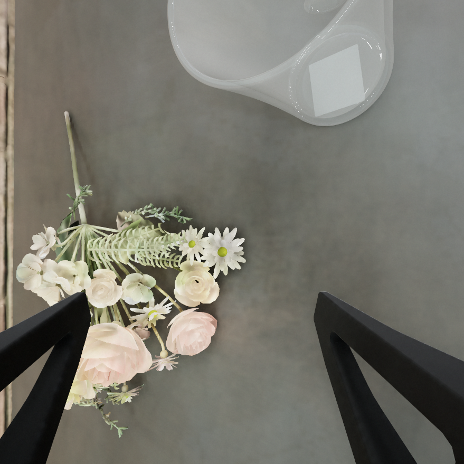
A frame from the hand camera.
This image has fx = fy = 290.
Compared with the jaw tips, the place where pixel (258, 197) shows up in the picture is higher.
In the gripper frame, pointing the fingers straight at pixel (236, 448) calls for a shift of 2.3 centimeters right and 17.0 centimeters down.
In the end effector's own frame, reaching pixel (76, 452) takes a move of 16.3 centimeters left, 33.8 centimeters down and 11.2 centimeters forward.
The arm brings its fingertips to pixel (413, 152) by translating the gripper 10.9 centimeters right, 4.5 centimeters up and 6.2 centimeters forward.
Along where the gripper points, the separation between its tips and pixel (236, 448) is 3.3 centimeters.
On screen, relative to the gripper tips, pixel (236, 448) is lower.
